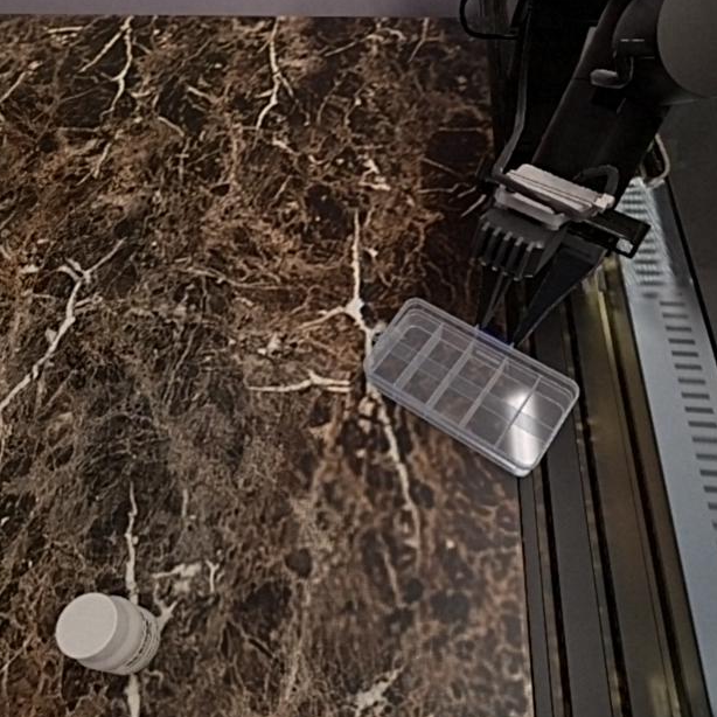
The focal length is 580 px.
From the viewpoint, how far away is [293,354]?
42.2 cm

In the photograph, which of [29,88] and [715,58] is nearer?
[715,58]

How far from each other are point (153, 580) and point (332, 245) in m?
0.279

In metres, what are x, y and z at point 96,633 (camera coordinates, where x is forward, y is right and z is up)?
(0.270, -0.122, -0.128)

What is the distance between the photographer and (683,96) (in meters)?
0.258

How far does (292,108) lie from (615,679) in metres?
0.537

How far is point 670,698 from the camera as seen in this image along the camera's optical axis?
1.013 feet

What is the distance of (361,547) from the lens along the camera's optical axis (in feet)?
1.138

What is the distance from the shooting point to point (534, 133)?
1.738ft

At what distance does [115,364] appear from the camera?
0.420 meters

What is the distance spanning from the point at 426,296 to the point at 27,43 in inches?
22.14

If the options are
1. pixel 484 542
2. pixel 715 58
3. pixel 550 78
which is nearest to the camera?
pixel 715 58

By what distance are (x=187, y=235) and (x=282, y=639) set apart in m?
0.324

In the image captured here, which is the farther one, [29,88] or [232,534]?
[29,88]

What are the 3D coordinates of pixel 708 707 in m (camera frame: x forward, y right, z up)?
(0.299, 0.178, -0.178)

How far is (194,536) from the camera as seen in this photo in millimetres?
352

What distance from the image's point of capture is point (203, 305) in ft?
1.469
